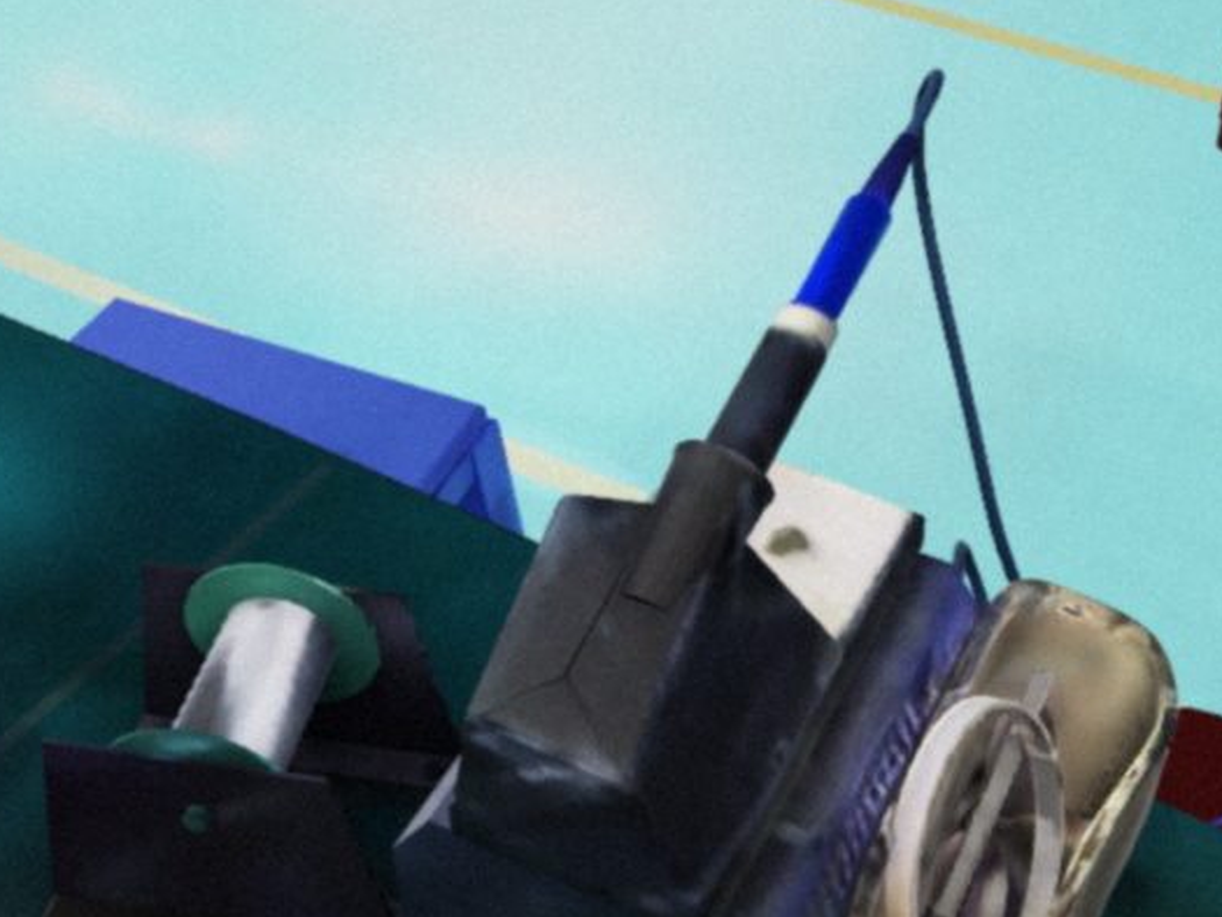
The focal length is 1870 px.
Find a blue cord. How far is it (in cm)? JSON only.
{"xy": [920, 180], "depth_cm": 61.4}
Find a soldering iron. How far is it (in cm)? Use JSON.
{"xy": [797, 327], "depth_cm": 51.6}
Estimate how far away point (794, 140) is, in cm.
216.9
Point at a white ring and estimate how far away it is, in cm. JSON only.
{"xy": [901, 855], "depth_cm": 48.7}
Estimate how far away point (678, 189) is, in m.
2.09
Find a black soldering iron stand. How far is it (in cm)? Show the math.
Position in the image: (624, 713)
Endpoints: (579, 888), (763, 470)
Size in the image = sqrt((763 - 579)^2 + (888 - 470)^2) = 457 px
Physical size ≈ 11.2 cm
Depth = focal length * physical size / size in the image = 1870 * 11.2 / 457 = 45.8 cm
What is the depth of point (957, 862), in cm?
53.1
